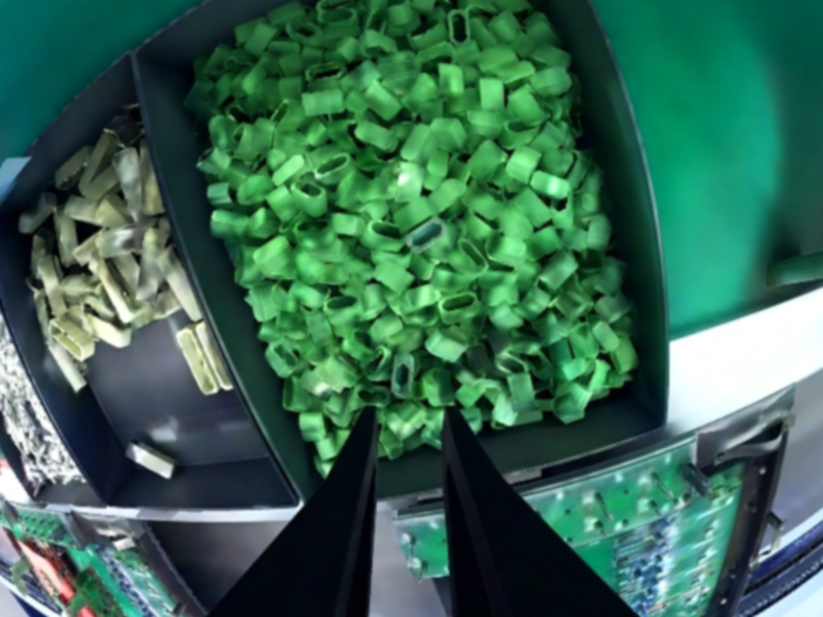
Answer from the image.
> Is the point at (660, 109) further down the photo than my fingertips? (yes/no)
No
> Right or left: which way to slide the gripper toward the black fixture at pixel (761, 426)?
right
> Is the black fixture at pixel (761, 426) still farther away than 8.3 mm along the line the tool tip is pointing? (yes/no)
Yes
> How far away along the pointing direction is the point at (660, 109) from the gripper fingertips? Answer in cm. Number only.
9.5
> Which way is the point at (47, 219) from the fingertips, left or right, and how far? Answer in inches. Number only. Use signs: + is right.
-9.0
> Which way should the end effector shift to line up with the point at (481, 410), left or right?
right
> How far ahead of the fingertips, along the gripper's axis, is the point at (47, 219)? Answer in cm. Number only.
10.4
